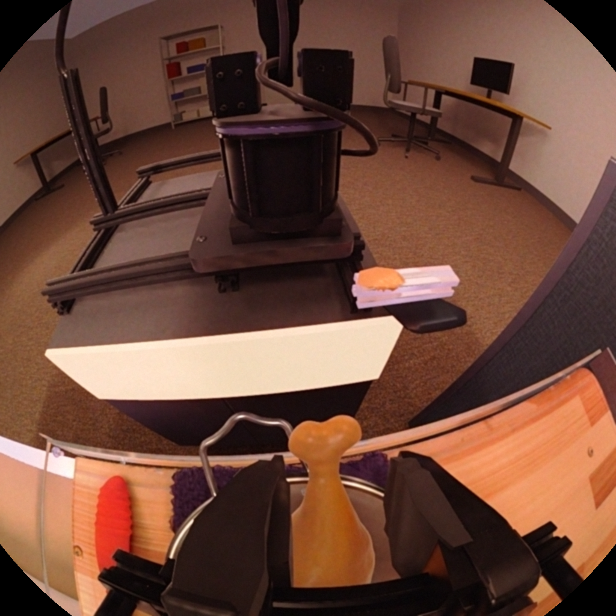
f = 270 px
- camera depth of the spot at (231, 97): 13 cm
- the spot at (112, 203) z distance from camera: 28 cm
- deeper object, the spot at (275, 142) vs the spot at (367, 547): The spot at (275, 142)
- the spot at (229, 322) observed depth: 22 cm
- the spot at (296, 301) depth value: 24 cm
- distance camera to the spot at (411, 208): 133 cm
